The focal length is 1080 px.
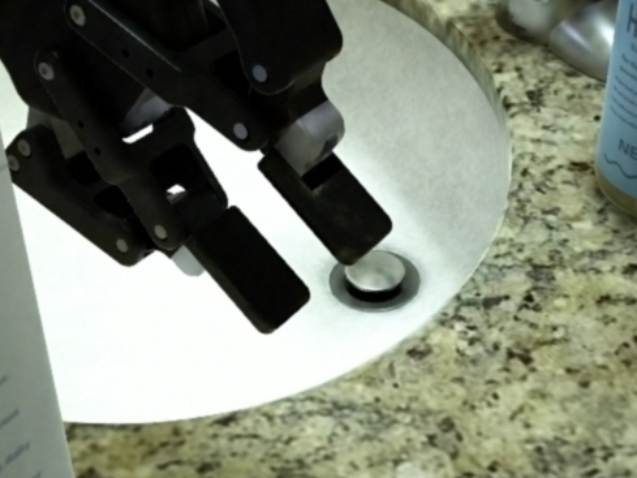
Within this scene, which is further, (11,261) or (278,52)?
(278,52)

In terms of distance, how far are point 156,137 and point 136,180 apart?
1.6 centimetres

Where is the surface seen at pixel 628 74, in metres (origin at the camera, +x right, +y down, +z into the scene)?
(0.119, -0.063, 0.418)

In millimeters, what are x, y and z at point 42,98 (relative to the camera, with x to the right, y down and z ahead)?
(-84, -43, 326)

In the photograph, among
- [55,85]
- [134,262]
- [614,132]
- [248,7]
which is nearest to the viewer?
[248,7]

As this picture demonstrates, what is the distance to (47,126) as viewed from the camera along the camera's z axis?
1.119 feet

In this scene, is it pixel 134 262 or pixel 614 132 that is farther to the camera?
pixel 614 132

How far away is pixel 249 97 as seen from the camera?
283 millimetres

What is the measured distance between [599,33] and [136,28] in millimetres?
320

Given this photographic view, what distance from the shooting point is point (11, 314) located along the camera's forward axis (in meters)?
0.19

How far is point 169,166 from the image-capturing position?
0.34 m

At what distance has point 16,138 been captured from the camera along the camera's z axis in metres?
0.34

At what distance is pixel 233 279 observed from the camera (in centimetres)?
31.7

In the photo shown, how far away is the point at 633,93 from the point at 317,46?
0.19m

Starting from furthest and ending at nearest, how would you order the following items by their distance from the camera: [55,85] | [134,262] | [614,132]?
[614,132] → [134,262] → [55,85]

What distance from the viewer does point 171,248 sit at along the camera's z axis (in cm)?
32.2

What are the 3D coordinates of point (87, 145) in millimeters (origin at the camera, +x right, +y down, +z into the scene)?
(-68, -28, 314)

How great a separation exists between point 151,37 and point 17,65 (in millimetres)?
61

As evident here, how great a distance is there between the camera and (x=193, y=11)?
0.968ft

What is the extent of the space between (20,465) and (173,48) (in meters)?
0.13

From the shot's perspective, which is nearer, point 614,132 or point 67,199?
point 67,199

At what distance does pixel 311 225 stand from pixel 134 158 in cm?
6.2

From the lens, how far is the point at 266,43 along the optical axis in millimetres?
265
